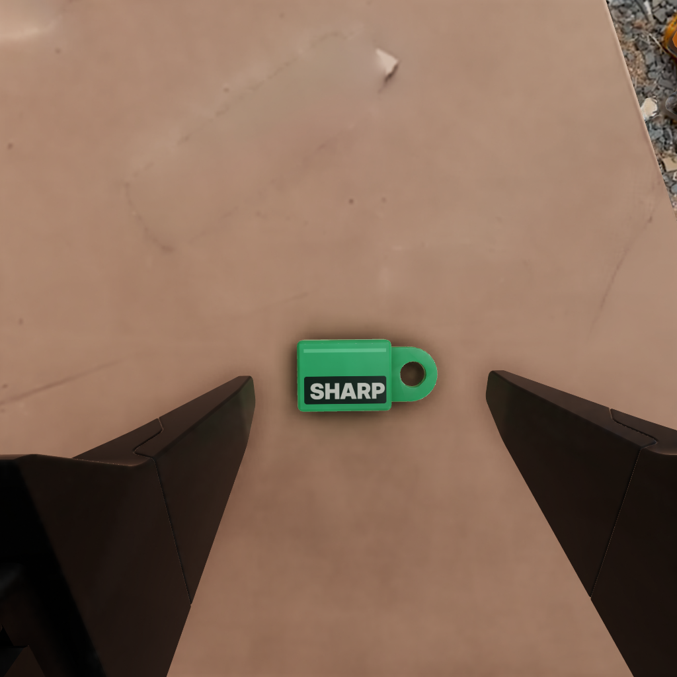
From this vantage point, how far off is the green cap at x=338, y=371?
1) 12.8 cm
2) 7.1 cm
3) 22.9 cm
1
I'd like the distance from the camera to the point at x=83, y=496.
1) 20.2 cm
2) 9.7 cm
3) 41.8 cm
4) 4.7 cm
4
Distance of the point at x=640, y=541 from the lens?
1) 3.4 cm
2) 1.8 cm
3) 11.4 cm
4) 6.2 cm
4
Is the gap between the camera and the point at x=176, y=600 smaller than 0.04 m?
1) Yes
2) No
2
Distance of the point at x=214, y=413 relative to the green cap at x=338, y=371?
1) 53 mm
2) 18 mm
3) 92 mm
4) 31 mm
1
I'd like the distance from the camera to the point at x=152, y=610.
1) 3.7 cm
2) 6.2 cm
2
